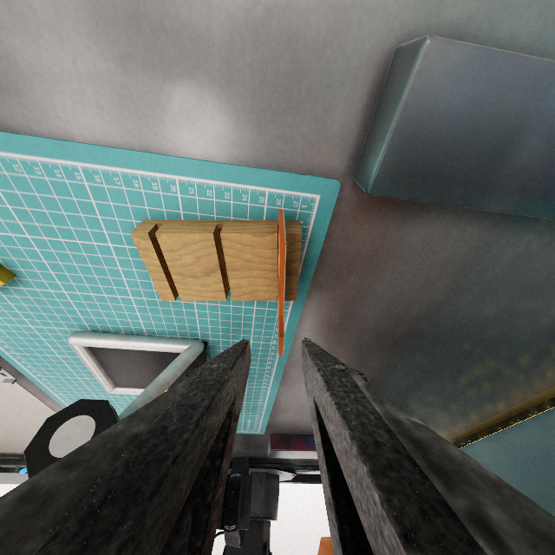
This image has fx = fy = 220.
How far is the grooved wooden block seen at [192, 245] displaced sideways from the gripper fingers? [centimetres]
About 4.9 cm left.
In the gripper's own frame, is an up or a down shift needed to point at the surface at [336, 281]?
Move the gripper down.
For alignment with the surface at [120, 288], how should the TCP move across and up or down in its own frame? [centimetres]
Go 12.2 cm left and 1.5 cm down.
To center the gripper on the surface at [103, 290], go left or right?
Pretty sure it's left.
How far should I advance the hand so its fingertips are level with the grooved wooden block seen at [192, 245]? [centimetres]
5.0 cm along the approach axis.
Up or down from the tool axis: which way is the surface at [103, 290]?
Shift down.
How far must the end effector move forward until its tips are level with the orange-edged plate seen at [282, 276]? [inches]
0.9 in forward.
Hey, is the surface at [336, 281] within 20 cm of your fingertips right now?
Yes.
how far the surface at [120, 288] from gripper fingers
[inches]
I estimate 5.8 in.
